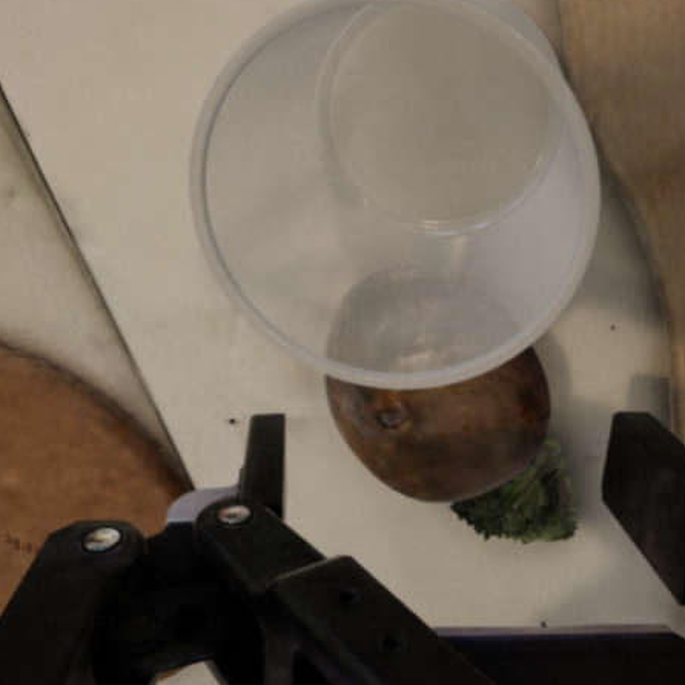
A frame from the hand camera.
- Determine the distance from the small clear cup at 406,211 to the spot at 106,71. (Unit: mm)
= 84
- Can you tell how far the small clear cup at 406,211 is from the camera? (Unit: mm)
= 198
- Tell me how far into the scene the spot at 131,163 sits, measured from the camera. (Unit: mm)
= 211
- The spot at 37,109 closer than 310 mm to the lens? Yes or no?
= yes
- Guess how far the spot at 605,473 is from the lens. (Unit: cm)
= 16.8
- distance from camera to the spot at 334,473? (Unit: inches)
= 9.7
